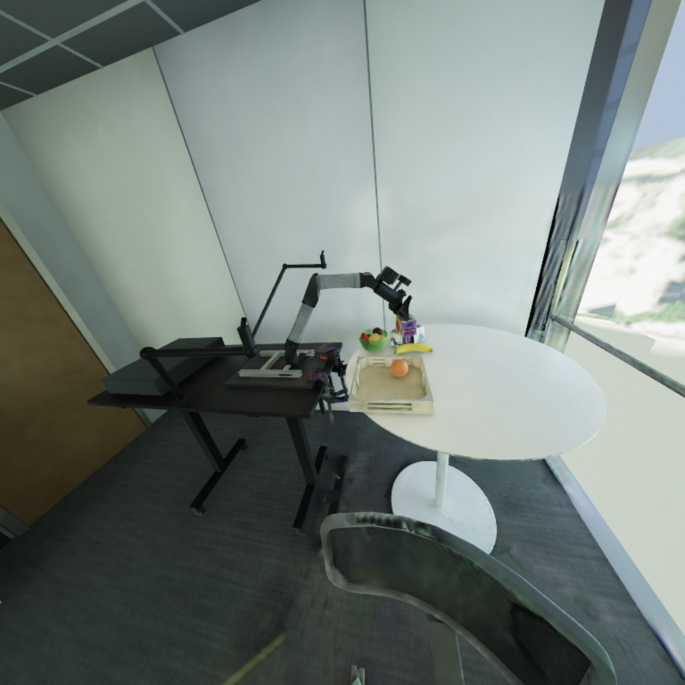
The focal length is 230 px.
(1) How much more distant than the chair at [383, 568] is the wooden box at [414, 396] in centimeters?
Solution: 28.2
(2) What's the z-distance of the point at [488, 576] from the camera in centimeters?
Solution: 42.5
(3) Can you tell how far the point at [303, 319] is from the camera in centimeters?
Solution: 102.5
